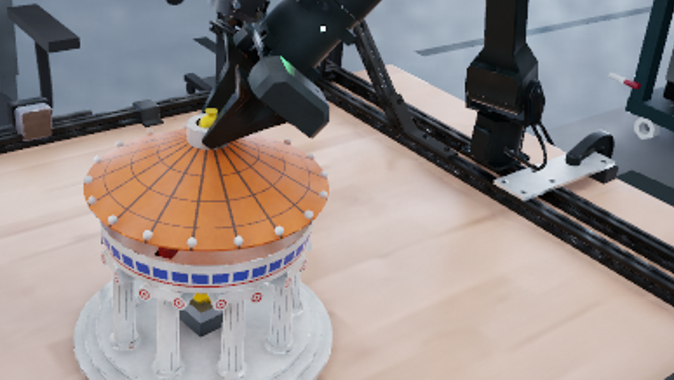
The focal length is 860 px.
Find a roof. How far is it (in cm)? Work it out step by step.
Position in the image: (248, 176)
Edges: (83, 182), (329, 182)
Apparent size = 329 - 83 = 246 px
Actual size ≈ 20.5 cm
Depth = focal length × actual size / apparent size = 860 × 20.5 / 246 = 71.7 cm
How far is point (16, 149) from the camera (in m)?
1.089
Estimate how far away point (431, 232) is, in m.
0.987
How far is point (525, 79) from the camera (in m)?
0.996
